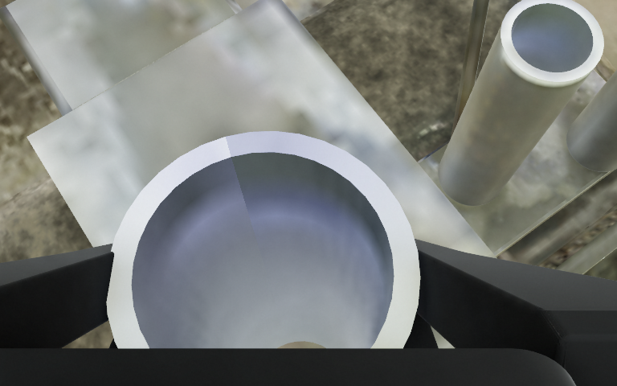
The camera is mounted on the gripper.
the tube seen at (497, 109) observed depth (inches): 12
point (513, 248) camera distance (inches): 18
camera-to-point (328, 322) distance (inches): 8
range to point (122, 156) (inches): 16
